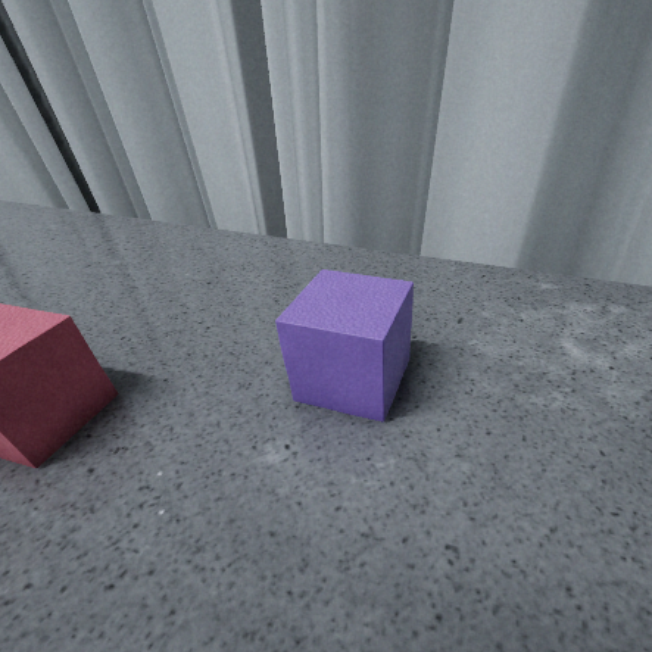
The depth of pixel (x=514, y=18) minus the depth of the purple block @ (x=358, y=330) comes out to 90 millimetres.
The nearer to the camera, of pixel (x=86, y=62) and pixel (x=293, y=306), is pixel (x=293, y=306).
Along the camera's viewing axis, the pink block @ (x=21, y=387) is 220 millimetres out.
